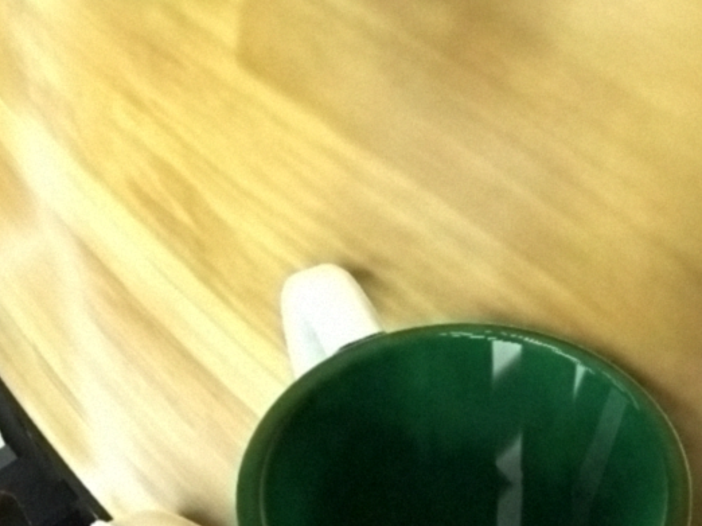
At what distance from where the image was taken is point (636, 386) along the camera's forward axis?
0.109 meters

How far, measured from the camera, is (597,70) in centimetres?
9.8

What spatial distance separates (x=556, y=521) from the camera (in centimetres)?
14.4

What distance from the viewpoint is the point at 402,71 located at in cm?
12.3

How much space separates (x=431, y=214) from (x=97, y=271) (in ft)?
0.599

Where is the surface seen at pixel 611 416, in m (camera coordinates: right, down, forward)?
(0.048, 0.029, 0.115)

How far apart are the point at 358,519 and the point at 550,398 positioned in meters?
0.054

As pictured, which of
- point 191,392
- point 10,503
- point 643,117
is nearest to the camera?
point 10,503

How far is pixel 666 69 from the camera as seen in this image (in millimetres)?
90

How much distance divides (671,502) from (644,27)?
0.072 metres

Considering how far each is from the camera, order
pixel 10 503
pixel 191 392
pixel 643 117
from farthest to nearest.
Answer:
pixel 191 392
pixel 643 117
pixel 10 503

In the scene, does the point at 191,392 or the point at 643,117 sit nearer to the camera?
the point at 643,117

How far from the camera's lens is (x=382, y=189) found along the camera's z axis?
0.461 ft

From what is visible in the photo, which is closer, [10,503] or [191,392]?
[10,503]

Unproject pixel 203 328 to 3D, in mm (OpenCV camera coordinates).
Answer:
(-50, 22, 224)

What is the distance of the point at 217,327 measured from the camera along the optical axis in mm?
217

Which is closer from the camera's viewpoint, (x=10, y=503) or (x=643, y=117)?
(x=10, y=503)

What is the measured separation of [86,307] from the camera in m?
0.299

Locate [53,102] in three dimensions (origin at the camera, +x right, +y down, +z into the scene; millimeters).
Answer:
(-114, -60, 233)

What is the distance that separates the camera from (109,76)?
196 millimetres

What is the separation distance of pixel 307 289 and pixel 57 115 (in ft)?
0.507

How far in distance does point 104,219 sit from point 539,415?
179 millimetres
